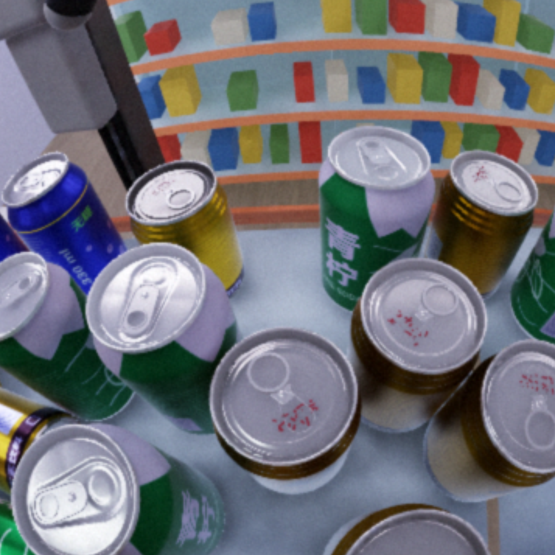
Operator: What's the range from the camera to the point at <78, 387>?
Robot: 19.3 cm
Operator: Along the viewing direction, how far away is the point at <226, 252>?
Robot: 25.2 cm
Operator: The standing gold can @ <265, 420> — depth?
Robot: 14.5 cm
Operator: Checking: how far is the standing gold can @ <265, 420> from the point at <308, 454>?
Robot: 2.2 cm
Operator: What's the camera depth reading for the point at <308, 454>?
Robot: 13.8 cm
Operator: Looking at this photo, what's the depth of the point at <131, 448>?
Robot: 12.4 cm
Operator: I need to know which is nearer the camera, the point at <129, 125> or the point at <61, 45>.
Robot: the point at <61, 45>
